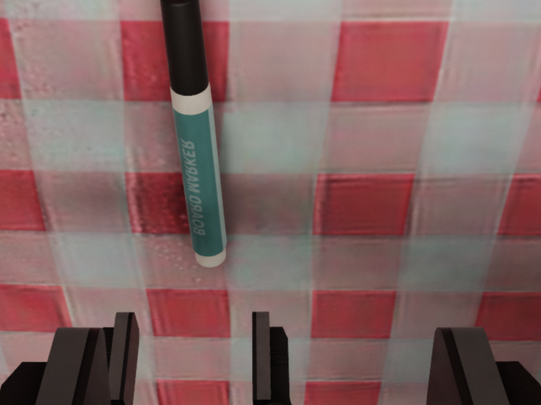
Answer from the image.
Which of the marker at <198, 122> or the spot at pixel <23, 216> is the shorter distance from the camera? The closer one is the marker at <198, 122>.
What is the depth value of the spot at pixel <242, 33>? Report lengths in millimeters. The camera is 370 mm from the spot at pixel <242, 33>.
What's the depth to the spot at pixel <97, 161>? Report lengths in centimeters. Depth: 42.1 cm.
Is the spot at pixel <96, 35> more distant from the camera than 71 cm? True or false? false
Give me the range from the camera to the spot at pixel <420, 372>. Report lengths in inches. It's about 21.3 in away.
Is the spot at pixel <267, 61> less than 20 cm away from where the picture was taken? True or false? false
